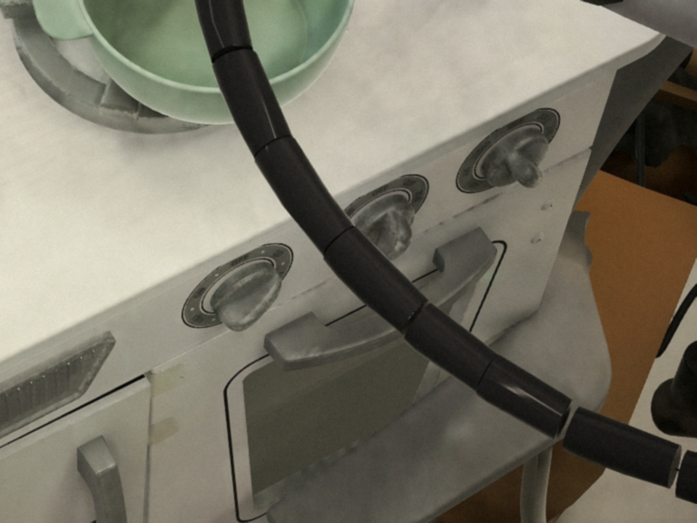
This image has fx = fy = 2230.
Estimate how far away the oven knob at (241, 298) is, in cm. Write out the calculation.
Actual span ≈ 3.4 cm
Edges: (220, 320), (274, 267)
Apparent span = √((274 − 220)² + (320 − 267)²) = 76 px
Distance = focal length × actual span / apparent span = 2230 × 3.4 / 76 = 99.8 cm
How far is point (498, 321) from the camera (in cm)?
123.2
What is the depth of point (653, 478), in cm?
49.5
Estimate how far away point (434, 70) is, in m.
1.02
